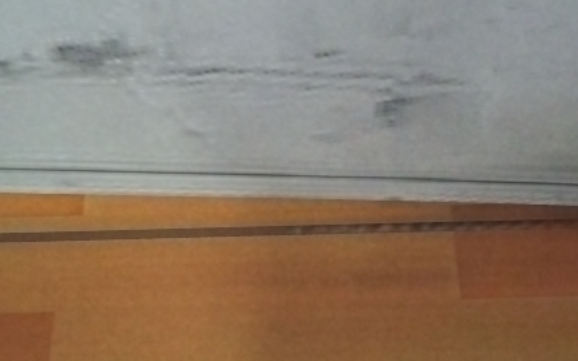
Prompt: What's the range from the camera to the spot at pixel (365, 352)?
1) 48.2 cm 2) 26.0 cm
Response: 2

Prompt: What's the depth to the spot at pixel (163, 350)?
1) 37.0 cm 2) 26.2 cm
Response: 2

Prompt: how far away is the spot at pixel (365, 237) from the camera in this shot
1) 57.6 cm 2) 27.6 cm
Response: 2

